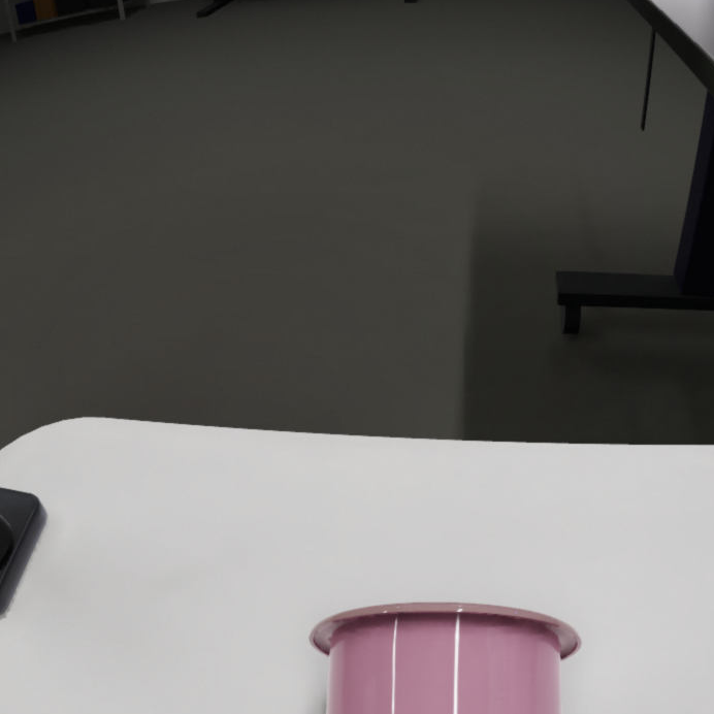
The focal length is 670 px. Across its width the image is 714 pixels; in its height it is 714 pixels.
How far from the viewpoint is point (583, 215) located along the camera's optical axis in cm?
150.2

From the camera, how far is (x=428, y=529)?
7.78 inches

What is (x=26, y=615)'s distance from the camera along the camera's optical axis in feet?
0.609

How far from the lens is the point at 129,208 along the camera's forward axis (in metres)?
1.757

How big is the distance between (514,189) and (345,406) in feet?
2.725

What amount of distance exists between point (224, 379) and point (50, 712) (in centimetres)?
104.2

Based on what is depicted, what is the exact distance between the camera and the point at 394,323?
4.130 ft

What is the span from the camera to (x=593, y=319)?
47.57 inches

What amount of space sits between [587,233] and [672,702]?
1.416 m

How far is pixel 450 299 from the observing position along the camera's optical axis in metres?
1.297

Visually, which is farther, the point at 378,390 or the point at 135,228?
the point at 135,228

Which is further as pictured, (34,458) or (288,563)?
(34,458)

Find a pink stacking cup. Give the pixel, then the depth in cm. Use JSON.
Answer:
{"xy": [464, 673], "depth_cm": 11.2}

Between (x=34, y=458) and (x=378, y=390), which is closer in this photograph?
(x=34, y=458)

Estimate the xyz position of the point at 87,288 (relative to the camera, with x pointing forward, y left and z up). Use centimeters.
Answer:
(147.5, 63.0, 15.4)

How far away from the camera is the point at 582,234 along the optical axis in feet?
4.712

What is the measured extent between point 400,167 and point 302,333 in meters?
0.722

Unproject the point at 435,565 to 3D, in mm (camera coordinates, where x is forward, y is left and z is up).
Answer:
(188, -22, -61)
